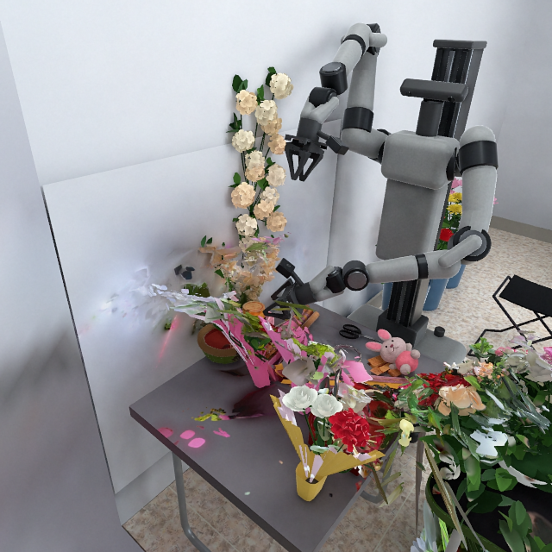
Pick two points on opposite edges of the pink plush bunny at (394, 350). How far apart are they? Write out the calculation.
Real size: about 7.1 cm
Opposite edges: (386, 361), (404, 340)
Apparent size = sqrt((404 - 386)^2 + (361 - 340)^2) = 28 px
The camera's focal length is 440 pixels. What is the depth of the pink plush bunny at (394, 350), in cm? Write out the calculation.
Distance from the camera = focal length * real size / apparent size = 440 * 7.1 / 28 = 111.6 cm
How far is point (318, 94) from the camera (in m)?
1.048
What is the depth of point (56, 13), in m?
0.686
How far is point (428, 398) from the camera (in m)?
0.892
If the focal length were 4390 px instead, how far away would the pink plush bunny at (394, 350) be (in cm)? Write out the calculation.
Distance from the camera = focal length * real size / apparent size = 4390 * 7.1 / 28 = 1113.2 cm
